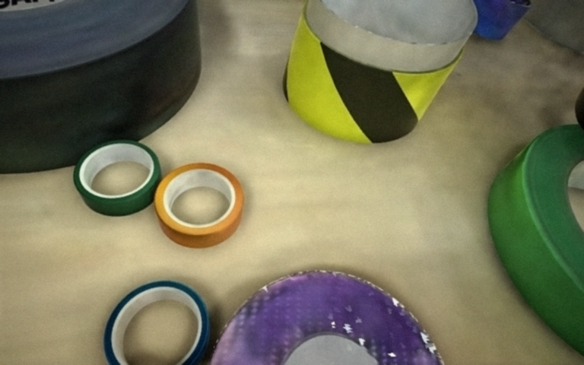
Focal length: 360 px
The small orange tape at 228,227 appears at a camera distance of 13.9 cm.
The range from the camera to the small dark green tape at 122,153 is 15.6 cm.
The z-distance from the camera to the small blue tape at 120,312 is 11.5 cm.
